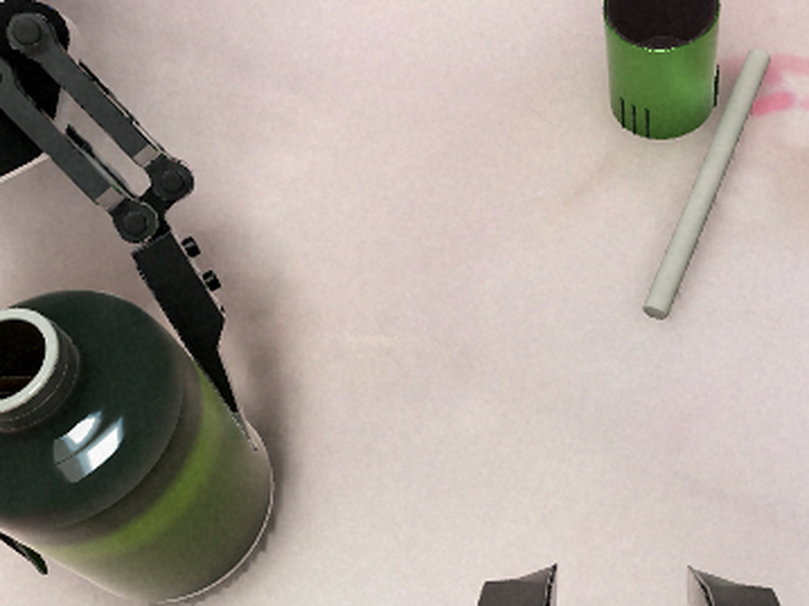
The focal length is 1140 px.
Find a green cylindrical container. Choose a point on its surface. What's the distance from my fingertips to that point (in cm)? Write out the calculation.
Where the fingertips would meet: at (621, 578), depth ≈ 22.9 cm
Green cylindrical container: at (670, 25), depth ≈ 37.2 cm
Ahead = object depth − fingertip depth = 37.2 − 22.9 = 14.3 cm
Right of the fingertips ≈ 2.7 cm
Down from the fingertips ≈ -14.4 cm
Distance = √(ahead² + right² + down²) = √(14.3² + 2.7² + (-14.4)²) = 20.5 cm
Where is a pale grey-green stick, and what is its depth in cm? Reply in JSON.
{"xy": [697, 215], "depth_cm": 35.2}
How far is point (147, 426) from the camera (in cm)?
25.3
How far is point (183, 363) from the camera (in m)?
0.270
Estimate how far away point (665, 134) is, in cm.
37.3
